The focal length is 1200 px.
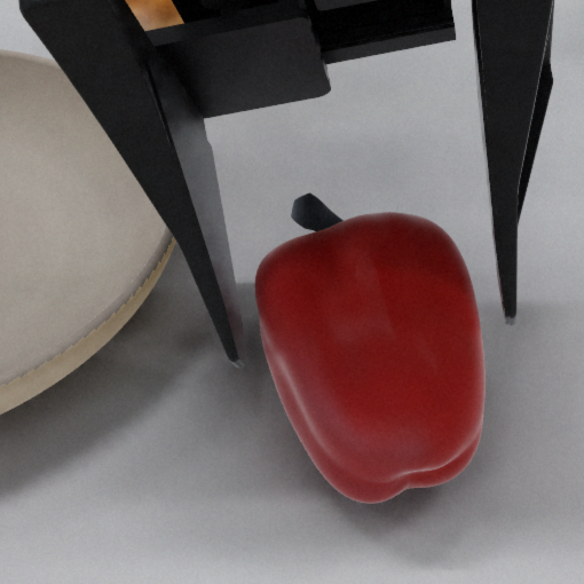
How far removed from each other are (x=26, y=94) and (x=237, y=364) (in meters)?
0.179

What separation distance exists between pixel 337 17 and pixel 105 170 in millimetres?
122

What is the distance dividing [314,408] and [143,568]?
6.0 cm

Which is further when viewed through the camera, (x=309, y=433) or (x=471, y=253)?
(x=471, y=253)

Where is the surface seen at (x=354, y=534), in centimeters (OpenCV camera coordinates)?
(1.6, 6.3, 31.1)

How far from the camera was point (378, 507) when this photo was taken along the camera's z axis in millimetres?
318

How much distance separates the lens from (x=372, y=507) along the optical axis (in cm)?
31.8

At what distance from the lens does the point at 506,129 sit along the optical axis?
0.983 feet

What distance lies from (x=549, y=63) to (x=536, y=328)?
0.082 m

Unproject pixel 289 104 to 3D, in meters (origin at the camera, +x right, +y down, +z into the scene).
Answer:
(-0.001, -0.076, 0.487)

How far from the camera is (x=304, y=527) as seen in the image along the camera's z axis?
1.028 feet

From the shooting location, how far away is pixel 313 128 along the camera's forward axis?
1.549ft

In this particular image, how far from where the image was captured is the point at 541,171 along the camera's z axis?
44.5 cm

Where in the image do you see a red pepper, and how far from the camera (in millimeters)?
(334, 354), 298 millimeters

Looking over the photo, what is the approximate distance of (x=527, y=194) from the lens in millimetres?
433

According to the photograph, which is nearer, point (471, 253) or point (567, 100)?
point (471, 253)

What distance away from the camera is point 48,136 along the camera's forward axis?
1.487 feet

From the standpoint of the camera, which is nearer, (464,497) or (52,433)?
(464,497)
